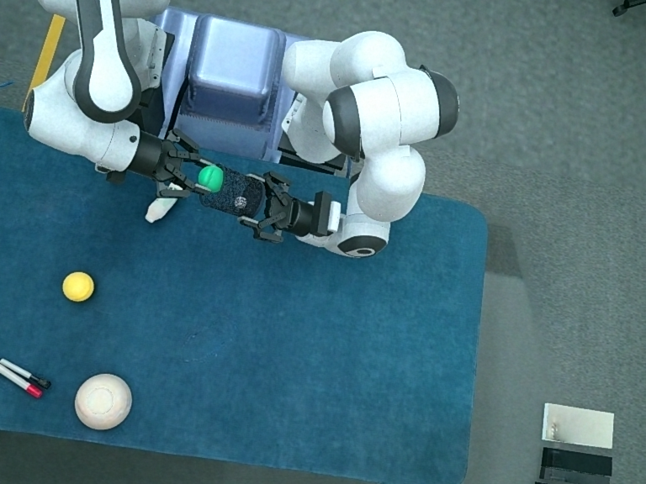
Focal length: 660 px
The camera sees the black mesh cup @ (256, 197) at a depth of 1.3 meters.
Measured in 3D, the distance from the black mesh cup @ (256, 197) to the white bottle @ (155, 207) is 0.3 meters.
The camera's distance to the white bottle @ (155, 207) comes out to 1.5 meters.
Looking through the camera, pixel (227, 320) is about 1.5 meters away.
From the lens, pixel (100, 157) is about 1.1 meters away.
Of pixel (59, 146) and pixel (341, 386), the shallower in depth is pixel (59, 146).
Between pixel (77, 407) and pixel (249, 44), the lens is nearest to pixel (77, 407).
